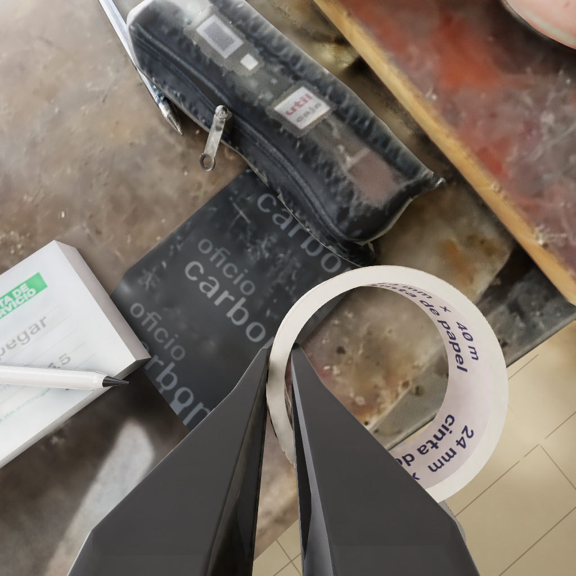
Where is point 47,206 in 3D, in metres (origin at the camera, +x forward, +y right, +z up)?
(0.168, -0.162, 0.055)

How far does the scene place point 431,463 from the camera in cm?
10.5

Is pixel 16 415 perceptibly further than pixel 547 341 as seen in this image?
No

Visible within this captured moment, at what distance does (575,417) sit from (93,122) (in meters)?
2.040

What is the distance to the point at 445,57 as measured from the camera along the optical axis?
0.148 metres

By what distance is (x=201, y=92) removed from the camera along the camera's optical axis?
0.475 ft

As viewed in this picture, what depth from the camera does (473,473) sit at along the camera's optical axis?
96 millimetres

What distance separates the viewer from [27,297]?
0.148 metres

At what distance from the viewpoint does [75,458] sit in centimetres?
15.3

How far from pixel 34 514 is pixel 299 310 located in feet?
0.685

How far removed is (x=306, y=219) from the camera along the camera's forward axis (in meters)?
0.146

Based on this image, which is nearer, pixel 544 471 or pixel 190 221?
pixel 190 221

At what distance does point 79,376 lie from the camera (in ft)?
0.444

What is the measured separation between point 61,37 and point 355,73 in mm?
213

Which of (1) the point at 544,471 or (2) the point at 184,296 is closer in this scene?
(2) the point at 184,296

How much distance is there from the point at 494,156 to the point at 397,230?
6.3cm

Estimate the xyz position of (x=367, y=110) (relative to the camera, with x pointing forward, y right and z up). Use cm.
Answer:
(14.2, 4.5, 10.1)
